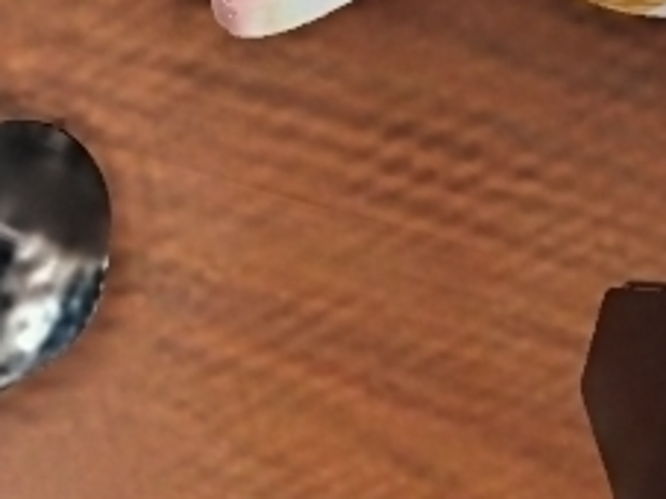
Distance of the utensil at pixel column 19, row 292 from the lens, in mm? Answer in JSON.
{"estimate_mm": 157}
what is distance of pixel column 362, row 157 to the camera
I need it in mm. Answer in JSON.
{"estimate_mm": 172}
What's the z-distance of pixel column 112, row 92 from the camera, in mm? Answer in JSON.
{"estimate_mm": 169}
For this image, determine the depth of pixel column 558, row 294. I need it in mm. Answer in JSON.
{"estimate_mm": 175}
Depth reading at pixel column 259, row 113, in mm? Answer in JSON.
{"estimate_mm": 171}
How far is pixel column 218, row 303 from where the picture was taken, in mm? Answer in JSON.
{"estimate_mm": 172}
How much distance lies between pixel column 112, row 92 and the utensil at pixel column 19, row 292, point to point, in mm? Answer in JSON.
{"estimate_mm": 33}
